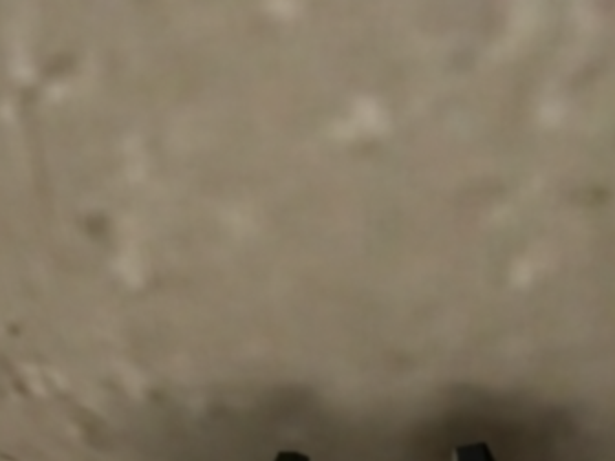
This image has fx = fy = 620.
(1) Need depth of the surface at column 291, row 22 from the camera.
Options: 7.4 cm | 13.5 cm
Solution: 7.4 cm
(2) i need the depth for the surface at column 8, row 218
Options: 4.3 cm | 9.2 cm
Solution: 9.2 cm
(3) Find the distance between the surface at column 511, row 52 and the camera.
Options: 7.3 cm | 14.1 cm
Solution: 7.3 cm
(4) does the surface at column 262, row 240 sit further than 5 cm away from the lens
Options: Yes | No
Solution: Yes
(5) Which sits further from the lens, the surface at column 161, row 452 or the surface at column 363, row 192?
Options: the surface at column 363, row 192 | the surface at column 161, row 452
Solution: the surface at column 161, row 452
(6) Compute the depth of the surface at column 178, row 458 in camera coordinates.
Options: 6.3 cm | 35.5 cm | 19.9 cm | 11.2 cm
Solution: 11.2 cm
